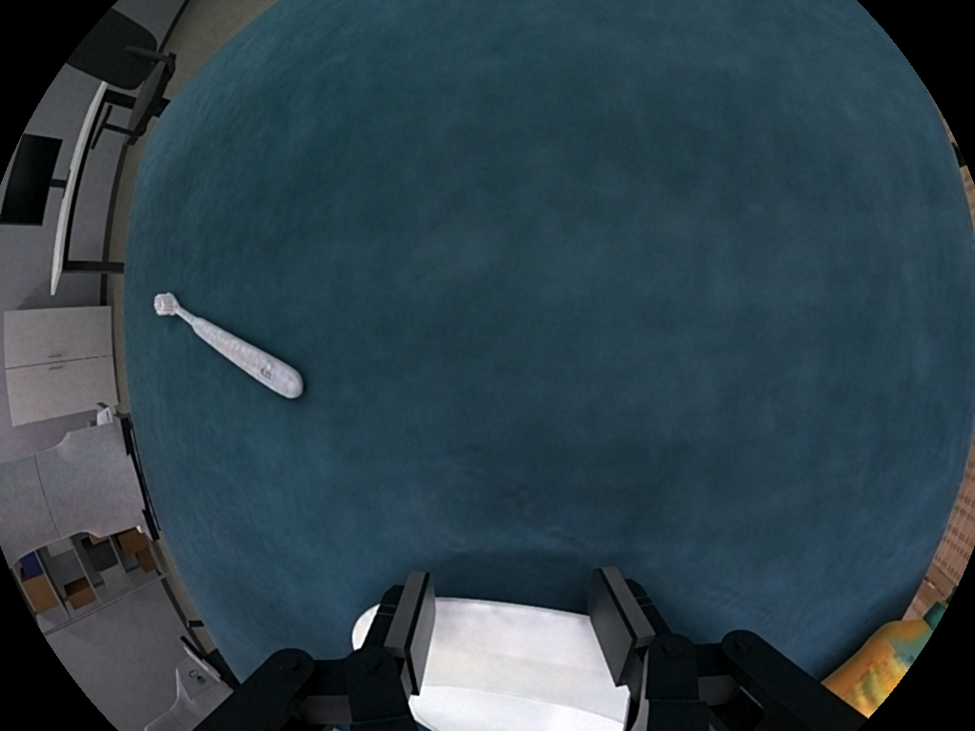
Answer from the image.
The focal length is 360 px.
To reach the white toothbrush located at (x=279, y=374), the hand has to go left.
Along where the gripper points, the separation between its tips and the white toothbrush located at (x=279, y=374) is 5.7 centimeters.
